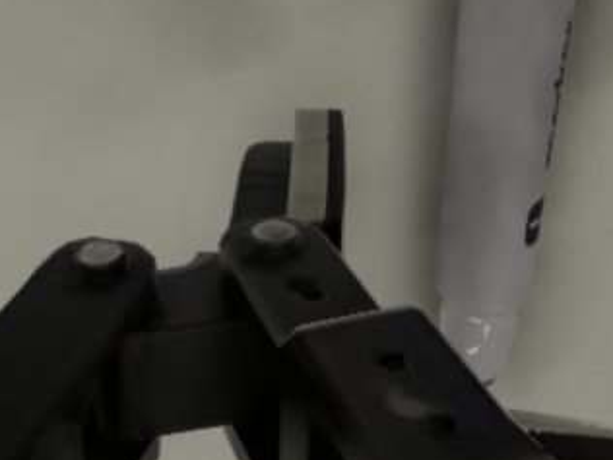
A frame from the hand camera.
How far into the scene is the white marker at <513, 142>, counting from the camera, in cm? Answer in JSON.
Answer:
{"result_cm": 16.9}
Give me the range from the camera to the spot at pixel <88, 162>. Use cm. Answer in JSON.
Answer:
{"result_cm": 19.2}
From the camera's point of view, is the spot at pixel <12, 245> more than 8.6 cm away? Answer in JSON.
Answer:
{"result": true}
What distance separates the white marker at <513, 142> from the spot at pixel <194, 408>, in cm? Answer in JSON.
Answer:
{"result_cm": 7.4}
